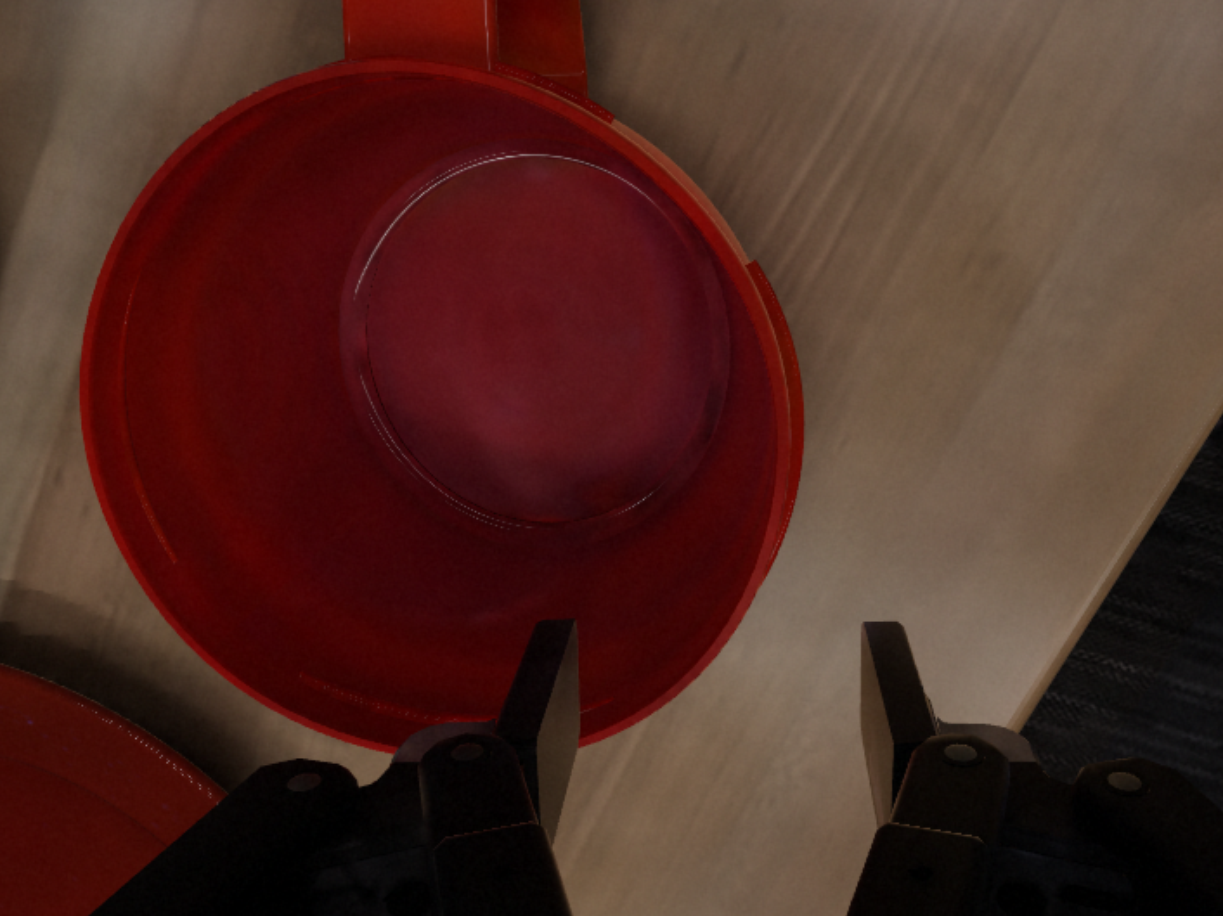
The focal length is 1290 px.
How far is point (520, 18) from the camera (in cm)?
28.7
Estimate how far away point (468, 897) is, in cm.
12.4
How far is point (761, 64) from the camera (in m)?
0.29
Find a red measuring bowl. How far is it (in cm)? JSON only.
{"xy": [376, 449], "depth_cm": 32.5}
